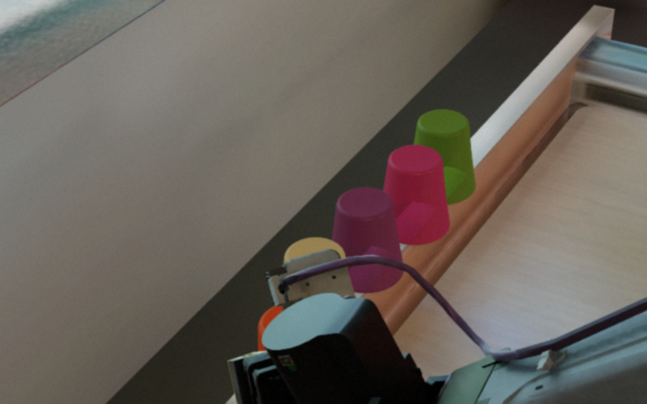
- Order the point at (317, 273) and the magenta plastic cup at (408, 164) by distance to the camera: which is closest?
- the point at (317, 273)
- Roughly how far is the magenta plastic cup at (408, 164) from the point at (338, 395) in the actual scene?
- 19.2 inches
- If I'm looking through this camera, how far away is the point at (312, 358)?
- 25.5 inches
